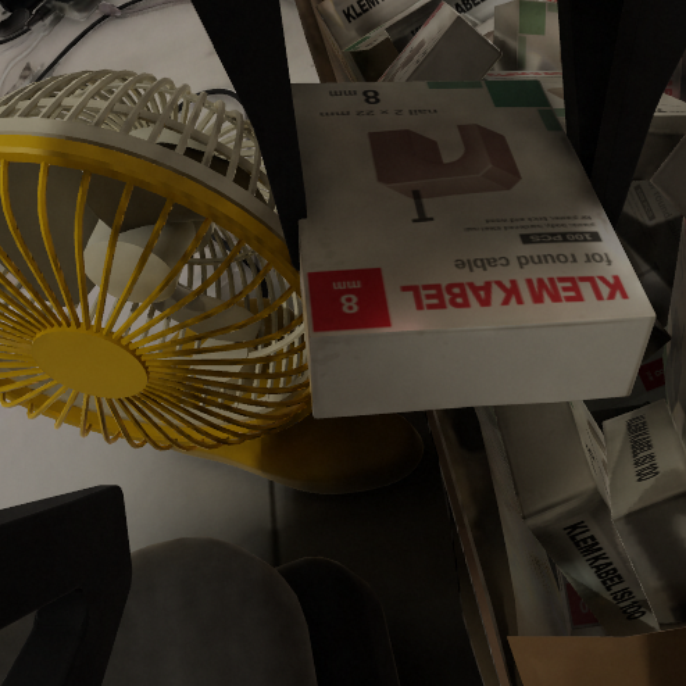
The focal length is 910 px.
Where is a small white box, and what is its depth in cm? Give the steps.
Position in the image: (452, 288)
Endpoints: (300, 251), (613, 230)
Apparent size = √((613 - 300)² + (251 - 230)²) = 314 px
Physical size ≈ 6.5 cm
Distance = focal length × physical size / apparent size = 910 × 6.5 / 314 = 18.8 cm
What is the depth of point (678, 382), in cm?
33.7
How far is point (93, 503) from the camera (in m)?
0.105
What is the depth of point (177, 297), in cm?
51.1
